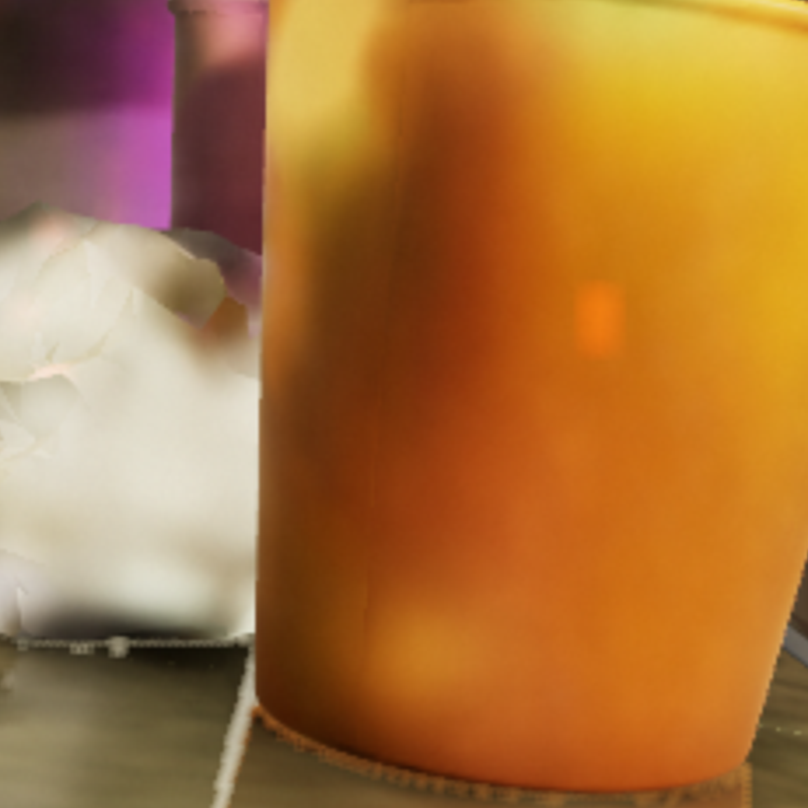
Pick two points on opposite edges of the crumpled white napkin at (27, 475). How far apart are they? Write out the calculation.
Real size ~ 5.4 cm
Endpoints: (23, 635), (36, 199)
Apparent size = sqrt((36 - 23)**2 + (635 - 199)**2) = 436 px
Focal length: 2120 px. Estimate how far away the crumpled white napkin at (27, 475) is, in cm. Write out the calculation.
Depth = focal length * real size / apparent size = 2120 * 5.4 / 436 = 26.3 cm
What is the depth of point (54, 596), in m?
0.252
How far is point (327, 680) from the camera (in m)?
0.220
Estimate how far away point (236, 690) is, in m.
0.242
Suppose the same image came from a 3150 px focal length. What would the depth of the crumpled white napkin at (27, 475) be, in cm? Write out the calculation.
Depth = focal length * real size / apparent size = 3150 * 5.4 / 436 = 39.0 cm
